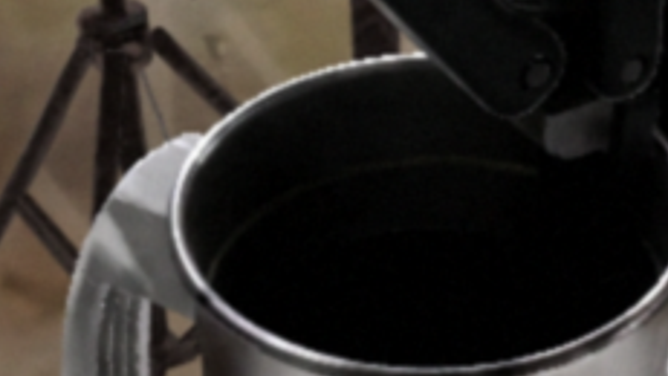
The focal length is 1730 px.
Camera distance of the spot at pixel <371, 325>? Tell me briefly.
Estimated at 0.343 m.

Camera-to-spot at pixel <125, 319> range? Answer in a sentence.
It's roughly 0.345 m from the lens.

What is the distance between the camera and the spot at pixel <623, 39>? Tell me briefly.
0.257 m or so.

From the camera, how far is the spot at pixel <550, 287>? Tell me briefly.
Close to 0.328 m.

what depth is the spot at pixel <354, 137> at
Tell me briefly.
Depth: 0.312 m.

